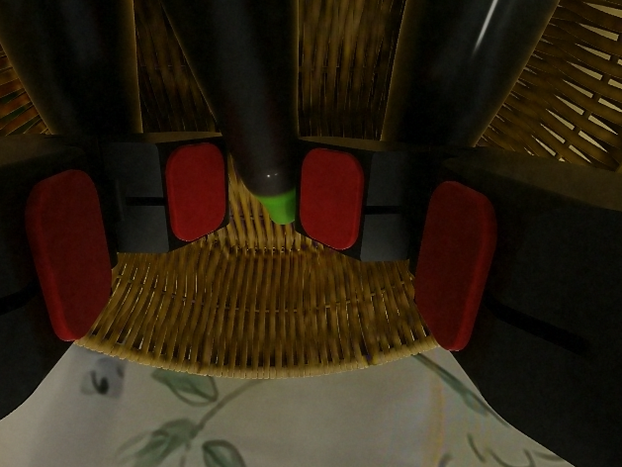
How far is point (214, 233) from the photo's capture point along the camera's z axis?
0.215 metres

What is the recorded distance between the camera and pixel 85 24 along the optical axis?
10.0 cm

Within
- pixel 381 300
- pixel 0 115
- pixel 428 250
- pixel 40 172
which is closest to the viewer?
pixel 40 172

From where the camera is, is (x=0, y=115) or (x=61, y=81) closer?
(x=61, y=81)

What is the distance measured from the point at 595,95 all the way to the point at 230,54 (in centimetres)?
12.2

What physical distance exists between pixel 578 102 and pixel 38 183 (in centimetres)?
16.4

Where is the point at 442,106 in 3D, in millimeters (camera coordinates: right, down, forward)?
(44, -43, 122)

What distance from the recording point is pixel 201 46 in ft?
0.327

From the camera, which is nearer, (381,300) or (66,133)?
(66,133)

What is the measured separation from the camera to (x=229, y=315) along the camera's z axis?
19.6 centimetres

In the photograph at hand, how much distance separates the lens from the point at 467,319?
68 millimetres

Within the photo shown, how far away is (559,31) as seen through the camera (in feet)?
0.439

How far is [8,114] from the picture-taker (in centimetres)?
14.4

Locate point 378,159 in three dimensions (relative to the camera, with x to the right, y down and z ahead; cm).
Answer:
(2.1, -2.3, 11.1)

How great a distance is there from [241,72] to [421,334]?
5.67 inches

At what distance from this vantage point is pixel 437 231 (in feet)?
0.268

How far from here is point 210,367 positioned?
0.584 ft

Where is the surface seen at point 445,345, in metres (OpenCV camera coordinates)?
(0.028, 0.024, 0.075)

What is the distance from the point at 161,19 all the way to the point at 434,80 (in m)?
0.106

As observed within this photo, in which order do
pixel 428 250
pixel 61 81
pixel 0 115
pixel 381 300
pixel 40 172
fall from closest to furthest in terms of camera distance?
pixel 40 172, pixel 428 250, pixel 61 81, pixel 0 115, pixel 381 300

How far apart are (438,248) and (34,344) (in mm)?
83

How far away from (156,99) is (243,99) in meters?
0.067
